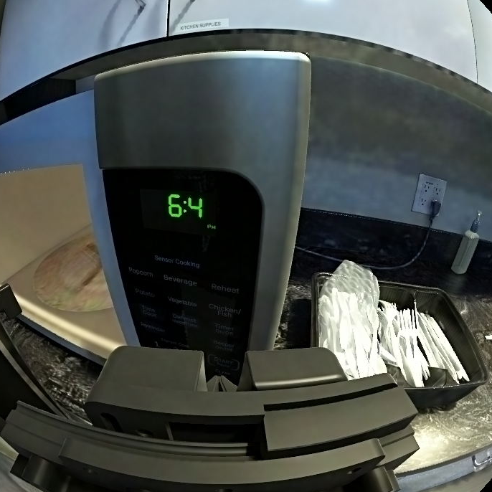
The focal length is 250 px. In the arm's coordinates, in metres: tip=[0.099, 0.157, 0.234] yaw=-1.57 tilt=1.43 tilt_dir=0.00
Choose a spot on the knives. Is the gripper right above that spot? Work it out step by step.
Knives: pixel (442, 364)
Going straight down, the gripper lands at: (217, 447)
Gap right in the image ≈ 0.335 m
Gap up in the image ≈ 0.035 m
Image right, in the arm's axes = (cos(yaw), sin(yaw)) = (cos(-1.57), sin(-1.57)) = (0.001, -1.000)
Image up, in the arm's axes = (-sin(yaw), cos(yaw)) = (1.000, 0.001)
Move = gap right · image right + gap up · image up = 0.335 · (0.001, -1.000) + 0.035 · (1.000, 0.001) = (0.035, -0.335) m
Goal = tip + move = (0.099, 0.157) + (0.035, -0.335) = (0.134, -0.178) m
Distance to move = √(0.035² + (-0.335)²) = 0.337 m
Lined up (within 0.02 m)? 0.337 ≥ 0.02, so no
